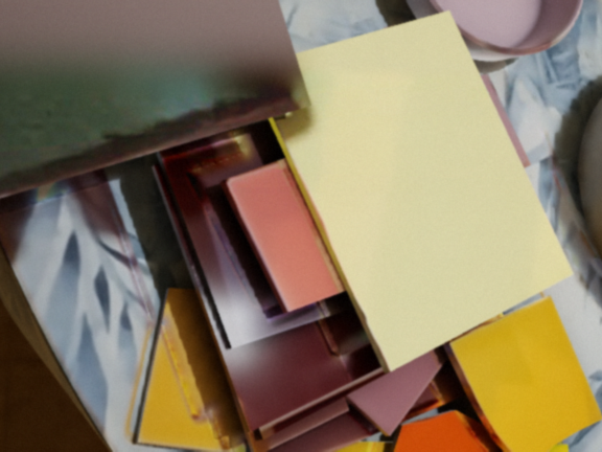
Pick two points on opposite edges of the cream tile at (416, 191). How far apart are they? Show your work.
Physical span ≈ 14.5 cm
Opposite edges: (345, 39), (479, 324)
Apparent span = √((479 − 345)² + (324 − 39)²) = 315 px
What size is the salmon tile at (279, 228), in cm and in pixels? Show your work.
Physical span ≈ 6.3 cm
Opposite edges: (252, 169), (313, 302)
Apparent span = √((313 − 252)² + (302 − 169)²) = 146 px
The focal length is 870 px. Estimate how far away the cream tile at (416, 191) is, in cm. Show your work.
Distance = focal length × physical span ÷ apparent span = 870 × 14.5 ÷ 315 = 40.0 cm
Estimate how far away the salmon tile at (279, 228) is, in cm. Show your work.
Distance = focal length × physical span ÷ apparent span = 870 × 6.3 ÷ 146 = 37.5 cm
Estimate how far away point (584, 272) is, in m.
0.492
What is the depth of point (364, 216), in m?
0.388
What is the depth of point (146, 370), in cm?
38.6
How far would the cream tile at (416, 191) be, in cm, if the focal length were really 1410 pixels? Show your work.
Distance = focal length × physical span ÷ apparent span = 1410 × 14.5 ÷ 315 = 64.9 cm
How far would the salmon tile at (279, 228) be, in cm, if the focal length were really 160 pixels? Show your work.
Distance = focal length × physical span ÷ apparent span = 160 × 6.3 ÷ 146 = 6.9 cm
